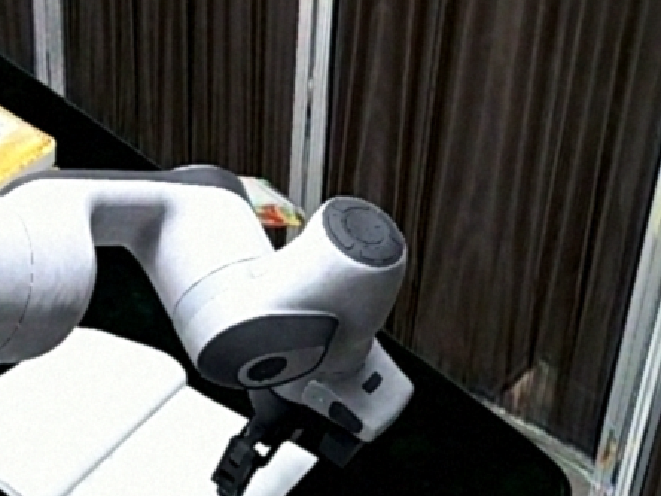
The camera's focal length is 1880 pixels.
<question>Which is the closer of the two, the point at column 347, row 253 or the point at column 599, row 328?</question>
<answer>The point at column 347, row 253</answer>
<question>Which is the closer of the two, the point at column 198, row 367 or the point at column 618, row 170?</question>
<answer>The point at column 198, row 367</answer>
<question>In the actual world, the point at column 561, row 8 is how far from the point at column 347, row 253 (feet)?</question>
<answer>About 2.7 feet</answer>
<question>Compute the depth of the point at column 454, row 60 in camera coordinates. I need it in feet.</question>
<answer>About 7.5 feet</answer>
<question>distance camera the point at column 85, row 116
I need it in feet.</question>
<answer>About 6.8 feet</answer>
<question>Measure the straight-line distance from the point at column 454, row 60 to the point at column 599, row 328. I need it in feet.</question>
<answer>About 1.2 feet</answer>
